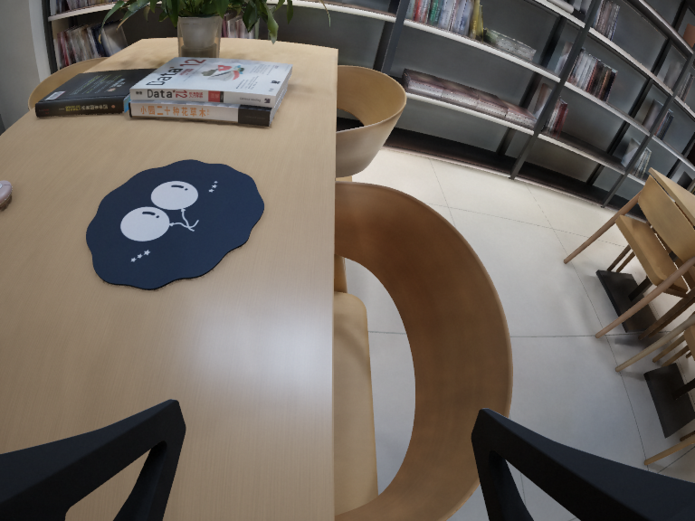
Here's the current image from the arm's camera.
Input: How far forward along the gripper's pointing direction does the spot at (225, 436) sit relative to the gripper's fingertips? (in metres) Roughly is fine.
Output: 0.09 metres.
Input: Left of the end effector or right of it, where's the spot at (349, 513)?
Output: Right.
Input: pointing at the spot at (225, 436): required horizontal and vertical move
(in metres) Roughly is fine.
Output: Left by 0.08 metres / down by 0.10 metres.
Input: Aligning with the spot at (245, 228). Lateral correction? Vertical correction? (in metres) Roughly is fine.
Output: Left by 0.10 metres / up by 0.01 metres.
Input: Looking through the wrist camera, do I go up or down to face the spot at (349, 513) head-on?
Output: Down.
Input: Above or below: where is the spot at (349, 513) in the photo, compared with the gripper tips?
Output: Below.
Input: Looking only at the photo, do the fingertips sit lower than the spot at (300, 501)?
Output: No.
